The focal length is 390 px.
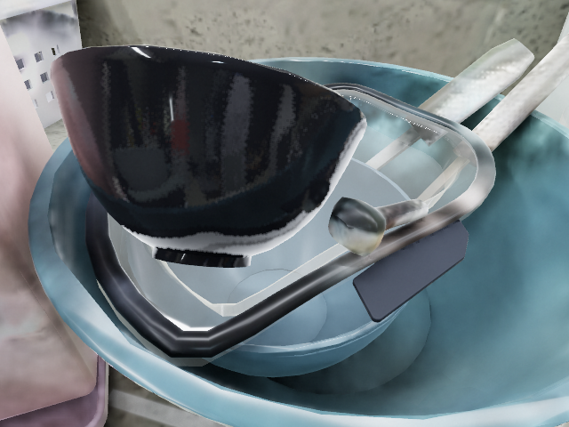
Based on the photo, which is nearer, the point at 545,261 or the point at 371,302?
the point at 371,302

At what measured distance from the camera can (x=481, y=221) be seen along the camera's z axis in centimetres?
24.4

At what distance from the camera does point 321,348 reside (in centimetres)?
13.8

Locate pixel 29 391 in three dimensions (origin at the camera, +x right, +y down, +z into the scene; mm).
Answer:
(-113, 79, 178)

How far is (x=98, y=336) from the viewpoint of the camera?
105mm

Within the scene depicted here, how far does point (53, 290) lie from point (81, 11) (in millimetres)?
450

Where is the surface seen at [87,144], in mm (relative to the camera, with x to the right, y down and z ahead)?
(-56, -20, 113)

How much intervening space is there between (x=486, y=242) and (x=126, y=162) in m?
0.212

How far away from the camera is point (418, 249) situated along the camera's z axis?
15.4 cm

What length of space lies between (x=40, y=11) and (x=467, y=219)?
0.411 meters

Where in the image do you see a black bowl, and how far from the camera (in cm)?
[268, 138], 10.6 cm

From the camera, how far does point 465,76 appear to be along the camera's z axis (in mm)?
242

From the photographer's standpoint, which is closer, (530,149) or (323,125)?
(323,125)

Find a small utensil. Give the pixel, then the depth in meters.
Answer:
(367, 232), 0.135 meters

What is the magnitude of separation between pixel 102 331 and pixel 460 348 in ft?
0.566

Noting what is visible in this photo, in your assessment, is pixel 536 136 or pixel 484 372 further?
pixel 536 136

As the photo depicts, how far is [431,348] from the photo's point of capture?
0.707ft

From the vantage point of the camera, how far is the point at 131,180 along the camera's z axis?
110mm

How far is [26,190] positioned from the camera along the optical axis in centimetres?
15.5
